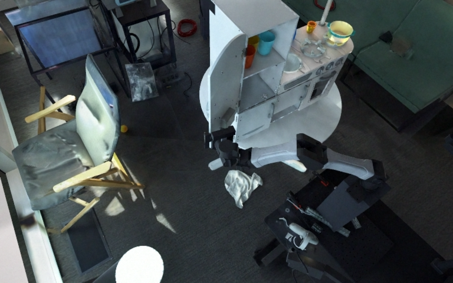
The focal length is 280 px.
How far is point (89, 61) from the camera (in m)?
1.761
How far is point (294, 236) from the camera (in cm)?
143.3
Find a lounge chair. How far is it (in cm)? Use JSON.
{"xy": [63, 168], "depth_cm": 194.2}
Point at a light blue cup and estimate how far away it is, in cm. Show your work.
Position in the image: (266, 50)
Edges: (261, 54), (268, 31)
Apparent span = √((268 - 261)² + (54 - 31)²) = 24 px
Real span ≈ 10.5 cm
Distance from the camera = focal length · real span / apparent span = 280 · 10.5 / 24 = 122.5 cm
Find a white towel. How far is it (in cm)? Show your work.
Position in the image: (245, 186)
Edges: (227, 173), (250, 193)
Apparent span = √((250 - 227)² + (193 - 173)²) = 30 px
Real span ≈ 26.3 cm
Distance from the camera = focal length · real span / apparent span = 280 · 26.3 / 30 = 245.5 cm
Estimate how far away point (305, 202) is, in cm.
151.9
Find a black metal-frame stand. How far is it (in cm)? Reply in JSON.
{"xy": [126, 16], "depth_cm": 240.2}
